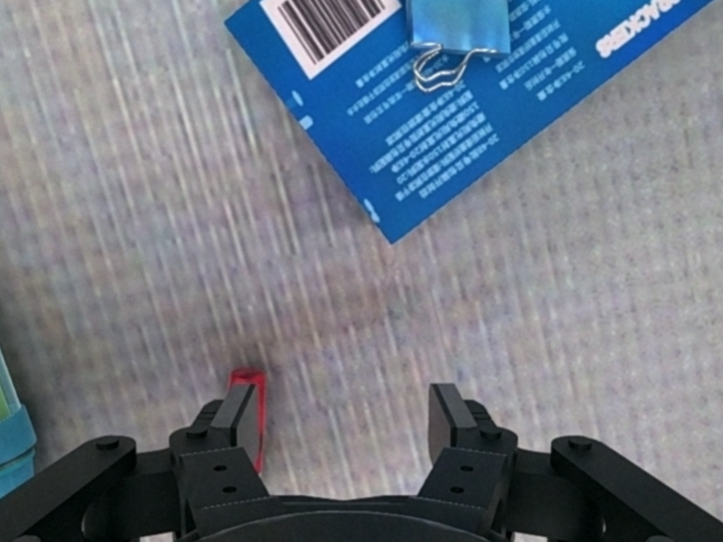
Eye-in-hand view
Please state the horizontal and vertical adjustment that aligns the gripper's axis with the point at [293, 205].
2.2 cm left, then 5.5 cm up
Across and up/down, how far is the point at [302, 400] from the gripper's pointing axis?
1.9 cm left, then 3.3 cm down
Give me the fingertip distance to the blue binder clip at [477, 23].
13.3 cm
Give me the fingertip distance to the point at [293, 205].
12.4 cm
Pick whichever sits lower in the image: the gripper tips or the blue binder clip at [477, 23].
the gripper tips
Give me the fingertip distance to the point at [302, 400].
11.8 cm
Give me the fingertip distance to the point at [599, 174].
16.9 cm
